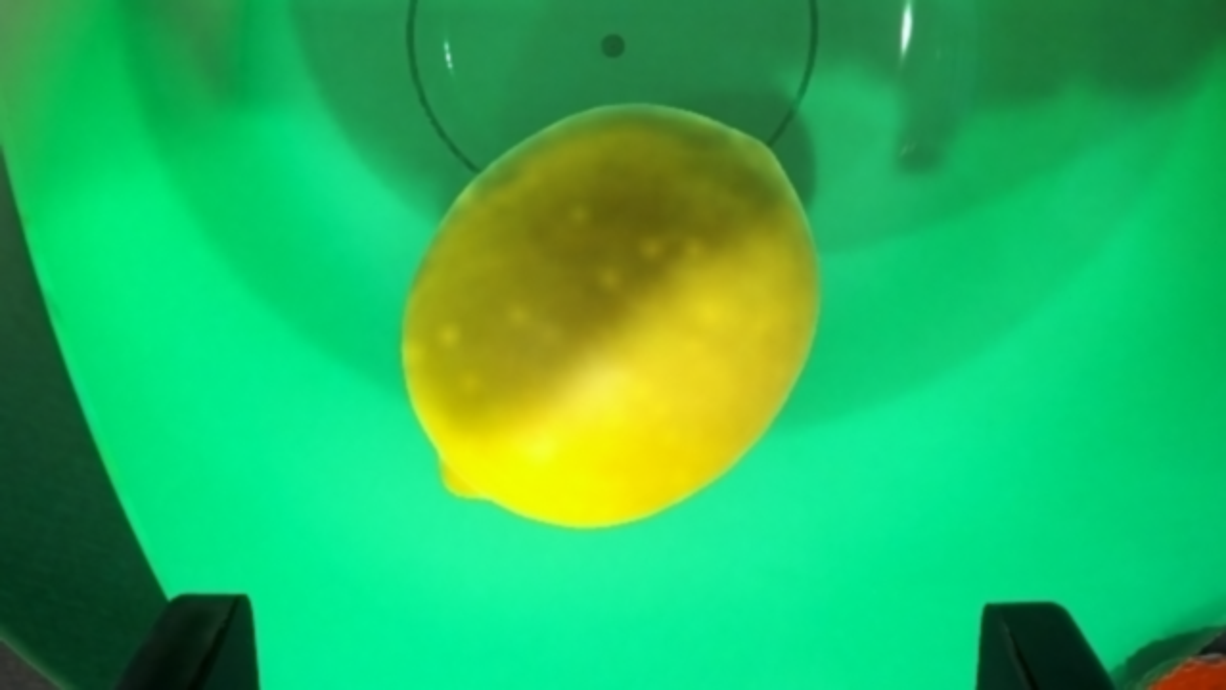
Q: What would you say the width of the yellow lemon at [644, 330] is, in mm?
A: 57 millimetres
